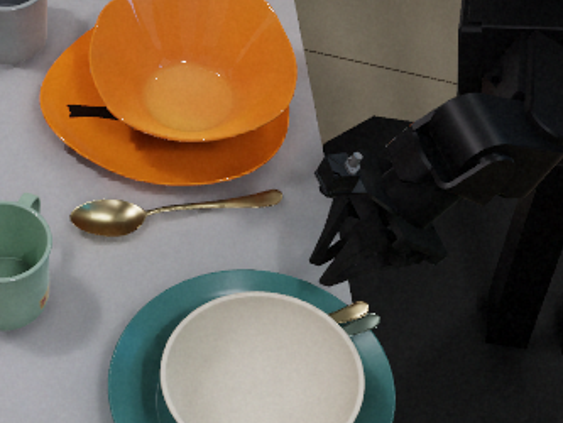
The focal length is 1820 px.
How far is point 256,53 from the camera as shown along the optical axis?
5.823ft

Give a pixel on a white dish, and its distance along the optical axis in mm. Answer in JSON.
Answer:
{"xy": [261, 383], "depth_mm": 1572}

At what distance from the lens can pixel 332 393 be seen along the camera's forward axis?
1544 mm

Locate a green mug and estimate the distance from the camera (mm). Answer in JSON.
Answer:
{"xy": [12, 286], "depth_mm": 1545}

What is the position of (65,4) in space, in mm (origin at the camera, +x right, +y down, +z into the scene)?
(-221, -212, 1849)

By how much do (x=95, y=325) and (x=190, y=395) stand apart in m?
0.129

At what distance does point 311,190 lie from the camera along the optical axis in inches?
68.12

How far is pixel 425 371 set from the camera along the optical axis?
87.41 inches

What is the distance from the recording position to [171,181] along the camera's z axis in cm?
169.9

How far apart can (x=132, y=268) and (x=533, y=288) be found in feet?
2.173

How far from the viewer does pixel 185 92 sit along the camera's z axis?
177.5cm

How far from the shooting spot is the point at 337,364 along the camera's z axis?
1547mm

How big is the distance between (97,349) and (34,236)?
115 mm

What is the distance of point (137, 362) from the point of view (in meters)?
1.565

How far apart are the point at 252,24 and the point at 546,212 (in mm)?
455

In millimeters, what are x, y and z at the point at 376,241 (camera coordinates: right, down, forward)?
(78, 24, 1501)

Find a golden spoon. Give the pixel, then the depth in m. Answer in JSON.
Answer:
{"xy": [115, 217], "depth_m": 1.688}

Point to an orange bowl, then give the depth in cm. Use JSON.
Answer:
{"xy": [213, 71], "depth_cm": 179.4}
